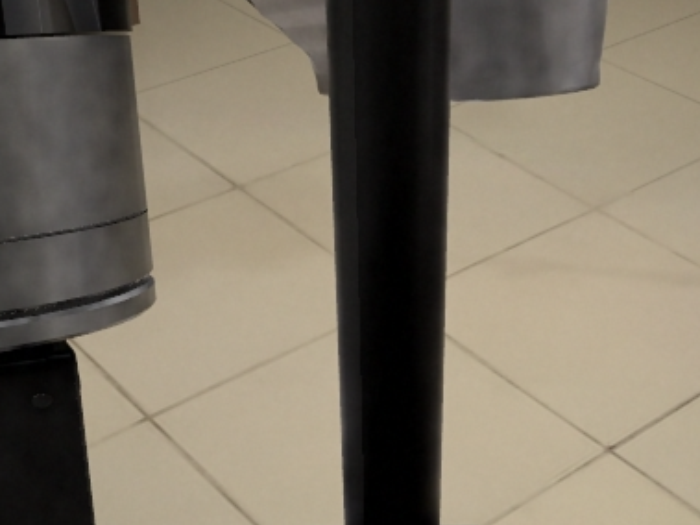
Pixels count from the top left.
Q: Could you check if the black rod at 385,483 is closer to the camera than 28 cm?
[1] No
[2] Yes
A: [2] Yes
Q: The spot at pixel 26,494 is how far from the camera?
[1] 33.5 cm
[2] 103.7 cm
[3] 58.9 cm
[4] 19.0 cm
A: [4] 19.0 cm
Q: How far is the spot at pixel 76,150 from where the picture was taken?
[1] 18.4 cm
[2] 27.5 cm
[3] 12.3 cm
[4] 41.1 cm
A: [1] 18.4 cm
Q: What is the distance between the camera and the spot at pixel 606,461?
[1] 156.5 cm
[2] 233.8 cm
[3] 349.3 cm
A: [1] 156.5 cm
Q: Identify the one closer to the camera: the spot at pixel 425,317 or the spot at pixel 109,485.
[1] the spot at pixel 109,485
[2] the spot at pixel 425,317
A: [2] the spot at pixel 425,317
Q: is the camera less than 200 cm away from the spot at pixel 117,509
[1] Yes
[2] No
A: [1] Yes
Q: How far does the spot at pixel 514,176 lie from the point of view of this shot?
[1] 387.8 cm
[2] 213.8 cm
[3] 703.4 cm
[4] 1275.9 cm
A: [2] 213.8 cm
